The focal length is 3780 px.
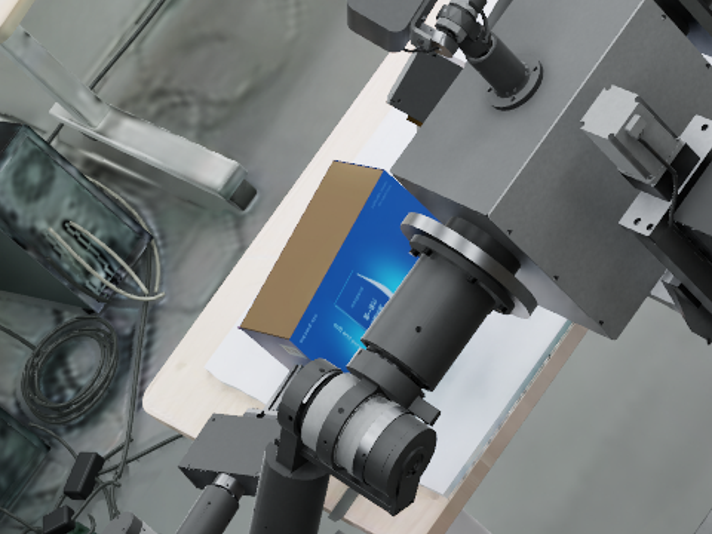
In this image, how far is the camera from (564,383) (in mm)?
5341

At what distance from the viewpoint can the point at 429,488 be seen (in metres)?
4.411

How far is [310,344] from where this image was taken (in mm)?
4457

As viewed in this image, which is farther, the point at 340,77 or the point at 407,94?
the point at 340,77

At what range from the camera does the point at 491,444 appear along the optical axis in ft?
14.451

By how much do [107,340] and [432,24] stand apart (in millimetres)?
1289

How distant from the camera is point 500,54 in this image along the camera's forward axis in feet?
12.723

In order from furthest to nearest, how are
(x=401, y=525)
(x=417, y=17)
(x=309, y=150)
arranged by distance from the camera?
(x=309, y=150) > (x=401, y=525) > (x=417, y=17)

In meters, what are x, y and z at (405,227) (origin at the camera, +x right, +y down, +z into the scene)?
(0.052, -0.041, 3.954)

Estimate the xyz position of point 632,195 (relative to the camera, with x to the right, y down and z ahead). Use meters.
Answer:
(0.289, -0.075, 3.949)

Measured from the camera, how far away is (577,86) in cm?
386.8

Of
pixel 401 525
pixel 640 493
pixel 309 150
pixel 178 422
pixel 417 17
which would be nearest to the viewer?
pixel 417 17

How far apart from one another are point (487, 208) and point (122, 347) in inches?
86.06

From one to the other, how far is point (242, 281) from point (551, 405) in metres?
0.679

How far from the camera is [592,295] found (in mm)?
3957

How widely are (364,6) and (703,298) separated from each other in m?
0.466

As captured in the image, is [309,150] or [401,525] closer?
[401,525]

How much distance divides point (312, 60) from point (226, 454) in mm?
1738

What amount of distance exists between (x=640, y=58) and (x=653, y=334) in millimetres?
1429

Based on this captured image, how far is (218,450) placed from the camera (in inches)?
175.27

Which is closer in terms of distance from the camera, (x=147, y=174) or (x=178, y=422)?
(x=178, y=422)

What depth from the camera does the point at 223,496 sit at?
14.431 feet

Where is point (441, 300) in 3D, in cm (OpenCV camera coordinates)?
(8.8, 3.5, 390.7)
